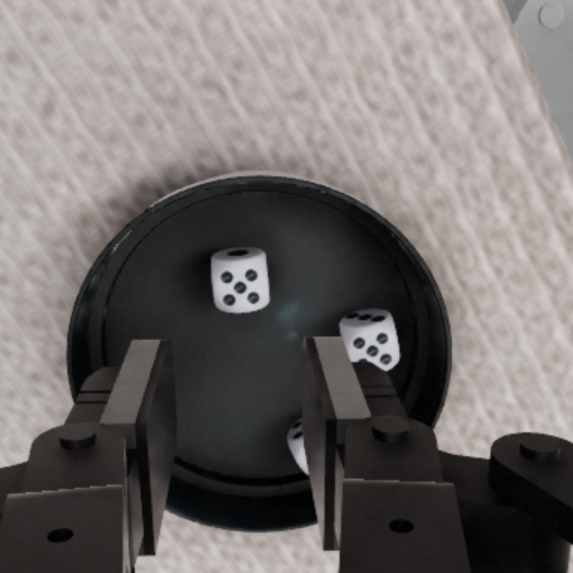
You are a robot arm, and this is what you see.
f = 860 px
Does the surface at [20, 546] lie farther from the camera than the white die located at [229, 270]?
no
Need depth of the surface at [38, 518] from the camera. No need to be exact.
9 cm.
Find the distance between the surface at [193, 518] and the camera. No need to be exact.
Around 19 cm.
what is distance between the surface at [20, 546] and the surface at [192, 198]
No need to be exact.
Estimated: 11 cm.
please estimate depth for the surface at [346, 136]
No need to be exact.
Its depth is about 19 cm.
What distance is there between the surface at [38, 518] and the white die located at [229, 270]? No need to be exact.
Looks like 10 cm.
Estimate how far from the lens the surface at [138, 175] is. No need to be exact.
Around 19 cm.
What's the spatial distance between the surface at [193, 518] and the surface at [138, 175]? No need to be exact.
Roughly 8 cm in a straight line.
